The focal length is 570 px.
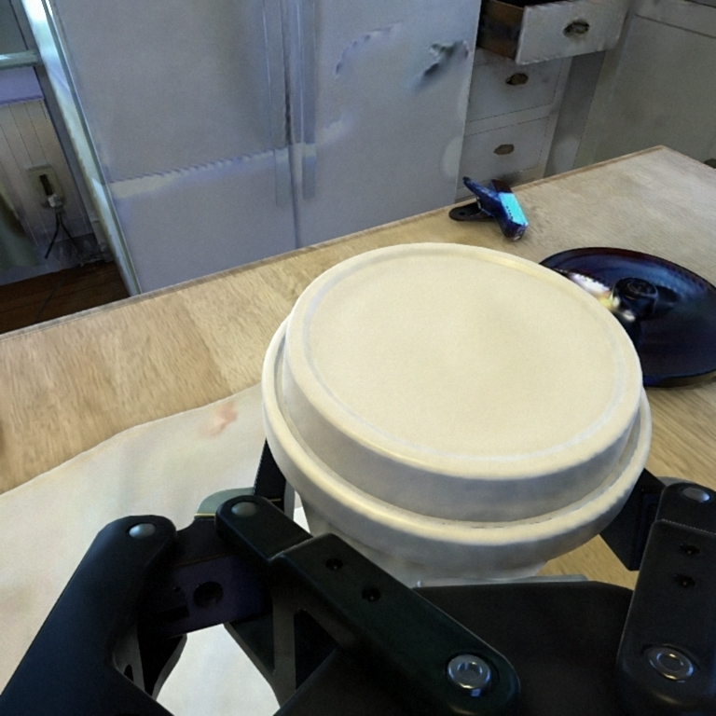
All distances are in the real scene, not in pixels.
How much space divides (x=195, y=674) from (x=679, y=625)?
20.5cm

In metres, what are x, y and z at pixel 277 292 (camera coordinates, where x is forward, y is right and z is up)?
(0.432, -0.061, 0.050)

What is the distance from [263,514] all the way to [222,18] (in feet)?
3.995

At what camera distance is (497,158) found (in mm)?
1822

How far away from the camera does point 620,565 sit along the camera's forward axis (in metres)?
0.277

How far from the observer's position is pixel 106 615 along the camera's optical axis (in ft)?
0.275

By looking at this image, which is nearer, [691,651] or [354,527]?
[691,651]

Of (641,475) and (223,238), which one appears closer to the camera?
(641,475)

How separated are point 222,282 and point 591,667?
400 millimetres

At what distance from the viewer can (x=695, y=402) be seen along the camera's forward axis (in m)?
0.355

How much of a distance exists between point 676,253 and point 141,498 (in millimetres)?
451

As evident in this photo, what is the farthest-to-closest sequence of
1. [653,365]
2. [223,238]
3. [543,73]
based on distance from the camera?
[543,73]
[223,238]
[653,365]

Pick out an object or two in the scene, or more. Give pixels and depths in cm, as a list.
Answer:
- clip [508,209]: 49.4 cm
- cup lid [511,469]: 9.9 cm

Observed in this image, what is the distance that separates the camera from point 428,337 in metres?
0.127

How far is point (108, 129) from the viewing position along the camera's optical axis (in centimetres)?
111.0

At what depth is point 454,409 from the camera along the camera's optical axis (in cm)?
11.1

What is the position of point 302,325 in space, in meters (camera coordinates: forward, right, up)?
(0.126, -0.012, 0.007)

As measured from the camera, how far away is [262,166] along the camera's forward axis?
4.321ft
